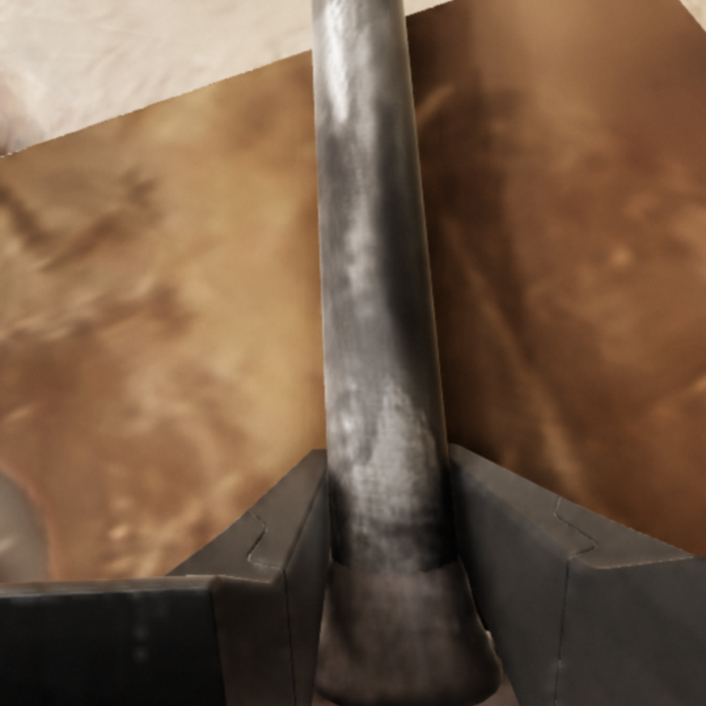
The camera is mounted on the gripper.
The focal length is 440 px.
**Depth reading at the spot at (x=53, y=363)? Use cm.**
About 11 cm

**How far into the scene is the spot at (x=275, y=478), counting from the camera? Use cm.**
About 11 cm

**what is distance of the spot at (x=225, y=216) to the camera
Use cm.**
About 12 cm

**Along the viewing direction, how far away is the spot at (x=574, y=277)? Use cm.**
About 12 cm

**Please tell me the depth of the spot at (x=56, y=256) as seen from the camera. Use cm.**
About 12 cm

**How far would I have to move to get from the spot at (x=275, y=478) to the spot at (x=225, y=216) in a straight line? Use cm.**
About 7 cm

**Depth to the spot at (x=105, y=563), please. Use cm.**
About 11 cm

